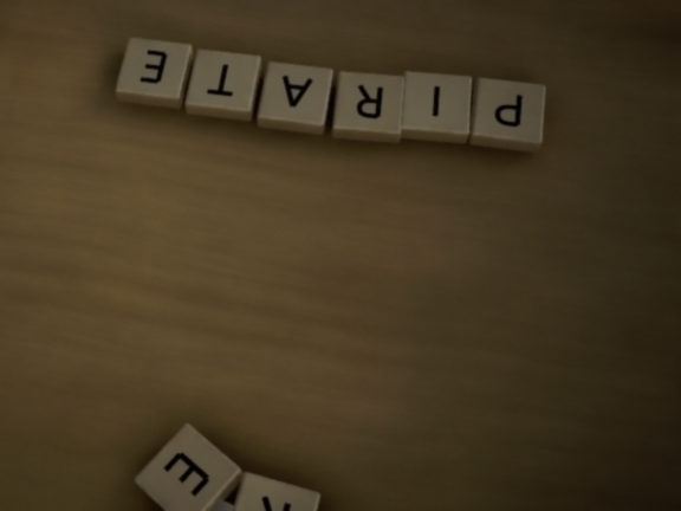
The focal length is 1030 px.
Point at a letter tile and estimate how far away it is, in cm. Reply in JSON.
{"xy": [293, 105], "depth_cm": 28.9}
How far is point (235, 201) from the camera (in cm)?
28.6
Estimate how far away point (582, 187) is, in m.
0.281
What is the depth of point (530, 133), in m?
0.281
